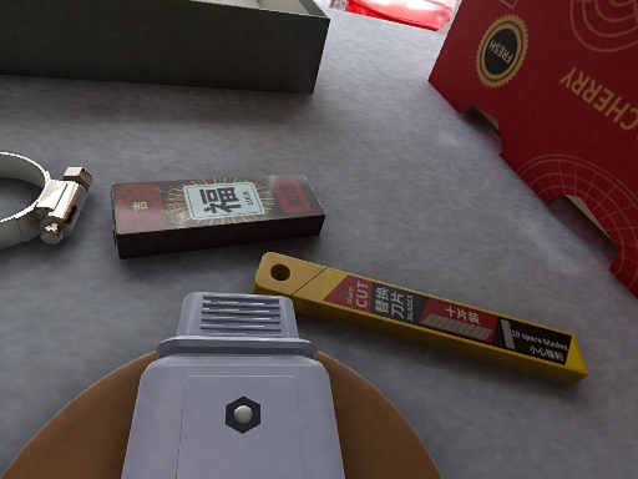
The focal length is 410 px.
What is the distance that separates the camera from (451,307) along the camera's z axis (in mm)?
131

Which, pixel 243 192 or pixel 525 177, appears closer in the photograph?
pixel 243 192

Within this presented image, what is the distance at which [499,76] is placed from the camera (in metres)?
0.23

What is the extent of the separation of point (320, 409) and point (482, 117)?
0.787 feet

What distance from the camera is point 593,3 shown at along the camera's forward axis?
17.6cm

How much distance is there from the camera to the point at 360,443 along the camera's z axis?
85mm

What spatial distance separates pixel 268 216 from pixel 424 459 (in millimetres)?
82

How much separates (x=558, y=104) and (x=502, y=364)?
13.4 centimetres

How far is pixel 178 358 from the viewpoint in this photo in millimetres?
65

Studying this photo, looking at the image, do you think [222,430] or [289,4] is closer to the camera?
[222,430]

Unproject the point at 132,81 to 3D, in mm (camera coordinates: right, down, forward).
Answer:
(-87, -74, 193)

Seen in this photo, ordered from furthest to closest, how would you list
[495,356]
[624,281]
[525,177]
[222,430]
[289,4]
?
[289,4] → [525,177] → [624,281] → [495,356] → [222,430]

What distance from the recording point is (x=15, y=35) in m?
0.17

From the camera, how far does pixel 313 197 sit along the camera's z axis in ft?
0.48

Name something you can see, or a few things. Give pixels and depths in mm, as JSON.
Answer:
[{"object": "yellow blade pack", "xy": [374, 299], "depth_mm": 126}, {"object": "metal hose clamp", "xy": [44, 218], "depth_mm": 117}]

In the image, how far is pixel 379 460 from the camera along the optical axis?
83 millimetres

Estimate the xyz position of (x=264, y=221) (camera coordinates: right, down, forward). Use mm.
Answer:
(-18, -6, 134)

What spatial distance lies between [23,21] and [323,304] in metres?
0.16
